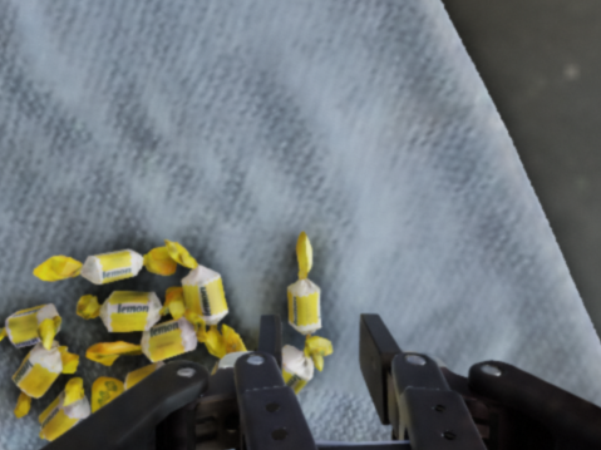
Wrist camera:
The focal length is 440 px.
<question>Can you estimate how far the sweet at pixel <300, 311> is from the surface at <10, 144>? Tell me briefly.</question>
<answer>Around 6 inches.</answer>
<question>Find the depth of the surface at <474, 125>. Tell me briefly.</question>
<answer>The surface at <474, 125> sits about 8 inches away.</answer>
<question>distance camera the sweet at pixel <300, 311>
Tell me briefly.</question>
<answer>The depth is 7 inches.</answer>
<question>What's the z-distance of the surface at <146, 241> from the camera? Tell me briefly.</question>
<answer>That's 8 inches.</answer>
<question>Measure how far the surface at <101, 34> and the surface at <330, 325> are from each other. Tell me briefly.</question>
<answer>It comes to 6 inches.</answer>
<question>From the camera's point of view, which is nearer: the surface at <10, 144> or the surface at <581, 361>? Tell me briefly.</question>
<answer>I'd say the surface at <10, 144>.</answer>
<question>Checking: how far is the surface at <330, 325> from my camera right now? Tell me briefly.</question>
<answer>I'd estimate 8 inches.</answer>
